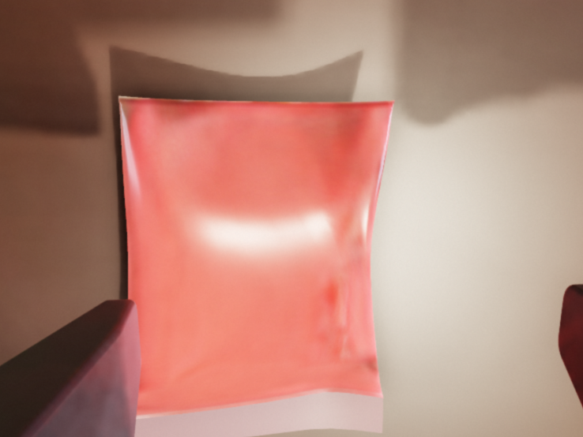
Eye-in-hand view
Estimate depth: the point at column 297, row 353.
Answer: 6.0 inches.
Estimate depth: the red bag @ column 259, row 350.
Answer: 5.9 inches.
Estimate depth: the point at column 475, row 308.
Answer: 6.5 inches.
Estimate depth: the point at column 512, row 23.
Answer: 5.7 inches.
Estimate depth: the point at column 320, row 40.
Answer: 5.7 inches.
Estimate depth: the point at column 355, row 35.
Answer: 5.7 inches.
